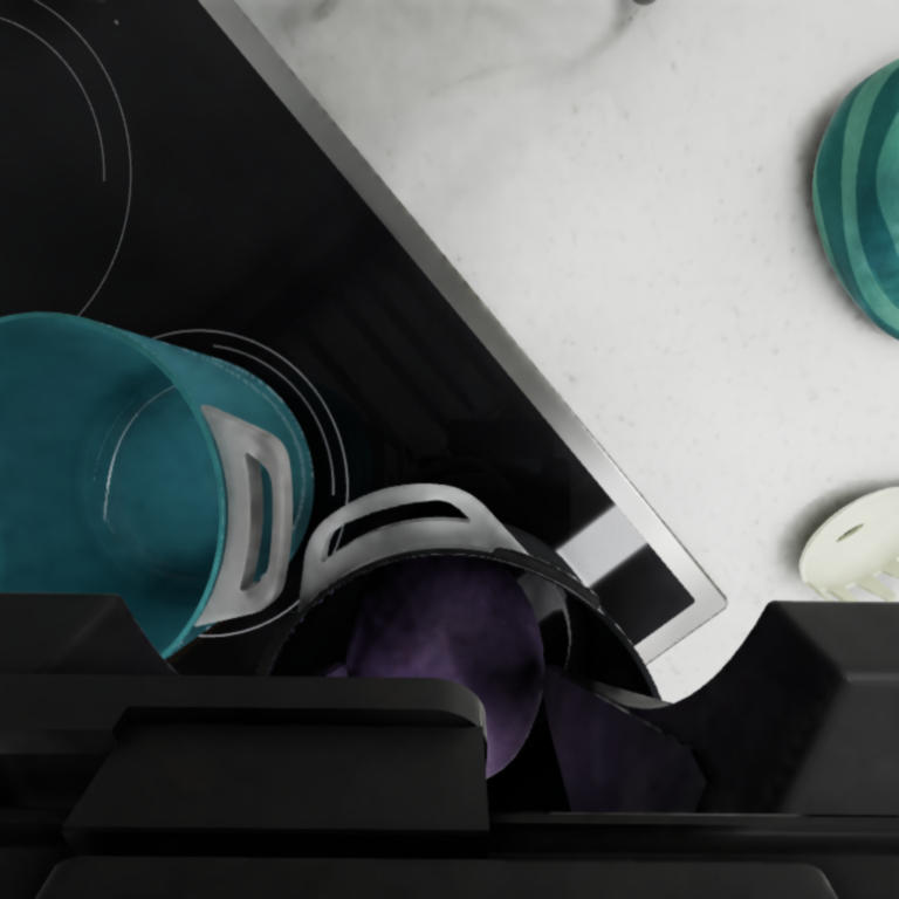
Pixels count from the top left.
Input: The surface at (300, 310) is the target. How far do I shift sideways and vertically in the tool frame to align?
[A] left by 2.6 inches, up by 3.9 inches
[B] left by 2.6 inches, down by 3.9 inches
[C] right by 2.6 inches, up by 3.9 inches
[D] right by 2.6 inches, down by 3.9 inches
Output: A
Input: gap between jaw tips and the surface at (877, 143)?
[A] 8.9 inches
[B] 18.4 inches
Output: A
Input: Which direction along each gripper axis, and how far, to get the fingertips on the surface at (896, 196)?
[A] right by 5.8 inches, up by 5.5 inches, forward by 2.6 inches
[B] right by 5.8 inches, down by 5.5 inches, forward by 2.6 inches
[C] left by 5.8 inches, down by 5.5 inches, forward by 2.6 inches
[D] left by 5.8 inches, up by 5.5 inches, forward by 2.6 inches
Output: A
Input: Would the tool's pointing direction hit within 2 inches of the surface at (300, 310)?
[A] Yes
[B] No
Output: B
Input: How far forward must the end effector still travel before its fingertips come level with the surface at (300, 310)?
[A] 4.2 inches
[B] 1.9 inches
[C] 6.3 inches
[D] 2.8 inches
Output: A
